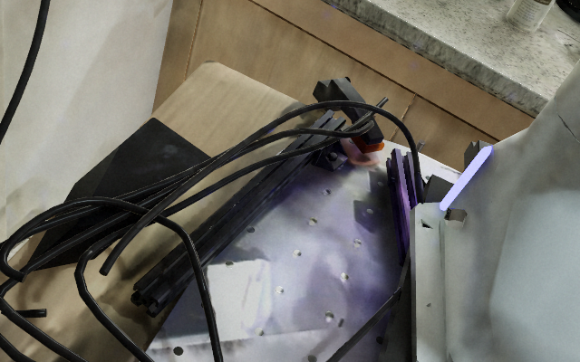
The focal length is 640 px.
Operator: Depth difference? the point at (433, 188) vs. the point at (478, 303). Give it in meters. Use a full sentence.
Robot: Taking the point at (478, 303) as the reference, the point at (433, 188) is farther away by 0.147 m.
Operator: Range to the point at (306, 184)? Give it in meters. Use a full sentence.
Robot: The distance between the lens and the point at (306, 184) is 0.551 m.
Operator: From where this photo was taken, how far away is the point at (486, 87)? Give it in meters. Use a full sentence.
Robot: The point at (486, 87) lies at roughly 0.922 m from the camera.
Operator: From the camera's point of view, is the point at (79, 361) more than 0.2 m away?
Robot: yes
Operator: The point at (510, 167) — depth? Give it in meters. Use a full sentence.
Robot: The camera is separated from the point at (510, 167) by 0.428 m.
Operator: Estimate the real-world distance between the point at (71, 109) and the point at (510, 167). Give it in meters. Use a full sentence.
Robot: distance from the point at (71, 109) to the point at (510, 167) is roughly 0.804 m
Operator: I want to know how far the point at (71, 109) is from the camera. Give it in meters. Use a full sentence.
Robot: Looking through the camera, the point at (71, 109) is about 1.045 m away.
